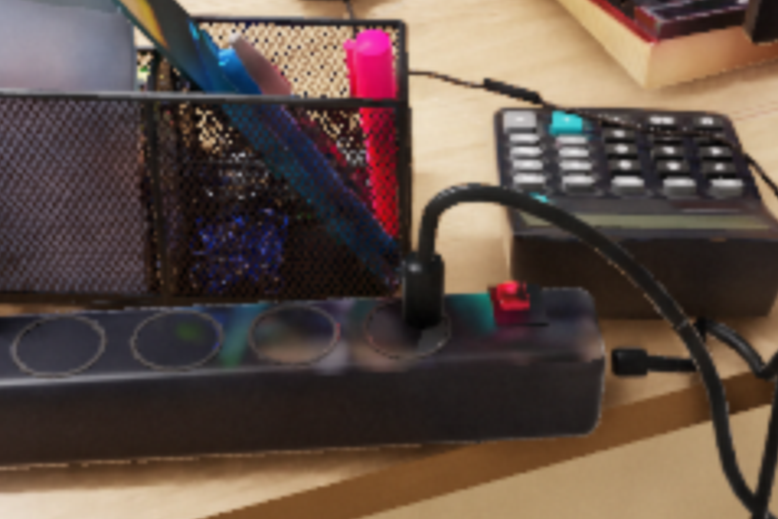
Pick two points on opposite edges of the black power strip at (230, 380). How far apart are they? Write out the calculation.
Physical span ≈ 5.8 cm
Opposite edges: (226, 303), (234, 456)
Span in pixels = √((234 - 226)² + (456 - 303)²) = 153 px
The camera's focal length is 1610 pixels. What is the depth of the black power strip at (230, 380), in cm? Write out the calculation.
Distance = focal length · physical span / span in pixels = 1610 · 5.8 / 153 = 61.0 cm
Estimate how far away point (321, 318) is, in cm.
61.2
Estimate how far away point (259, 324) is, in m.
0.607
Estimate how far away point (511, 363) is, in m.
0.598
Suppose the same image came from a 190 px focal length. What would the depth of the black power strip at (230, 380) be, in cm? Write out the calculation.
Distance = focal length · physical span / span in pixels = 190 · 5.8 / 153 = 7.2 cm
